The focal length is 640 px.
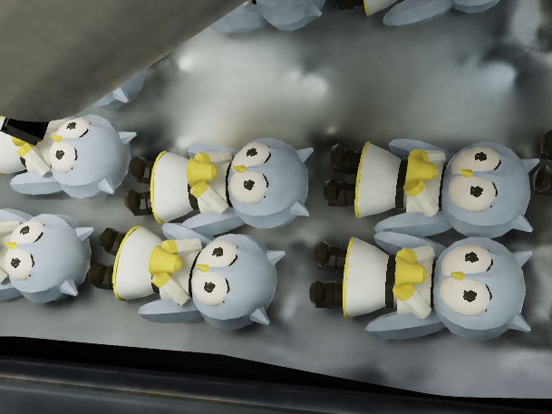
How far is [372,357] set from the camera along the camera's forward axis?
0.192 m

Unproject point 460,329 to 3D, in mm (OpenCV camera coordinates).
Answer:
(51, 34, 179)

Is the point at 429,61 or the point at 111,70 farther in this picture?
the point at 429,61

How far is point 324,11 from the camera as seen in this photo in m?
0.242

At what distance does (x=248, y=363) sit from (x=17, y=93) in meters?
0.198

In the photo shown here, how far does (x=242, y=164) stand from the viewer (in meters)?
0.196

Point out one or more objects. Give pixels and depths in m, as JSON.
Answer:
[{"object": "figurine", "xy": [463, 181], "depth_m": 0.182}]

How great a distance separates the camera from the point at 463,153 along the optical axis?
18.7 cm

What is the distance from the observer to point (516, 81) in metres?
0.217

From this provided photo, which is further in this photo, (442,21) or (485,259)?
(442,21)

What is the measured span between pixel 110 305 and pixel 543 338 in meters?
0.134

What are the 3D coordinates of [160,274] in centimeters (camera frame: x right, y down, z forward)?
(-3.4, 2.0, 19.2)

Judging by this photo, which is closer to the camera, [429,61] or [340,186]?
[340,186]

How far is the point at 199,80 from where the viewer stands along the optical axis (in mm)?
241

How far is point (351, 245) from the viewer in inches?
7.51

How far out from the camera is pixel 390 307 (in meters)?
0.188

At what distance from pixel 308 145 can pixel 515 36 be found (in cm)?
8.1

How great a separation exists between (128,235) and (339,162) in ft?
0.233
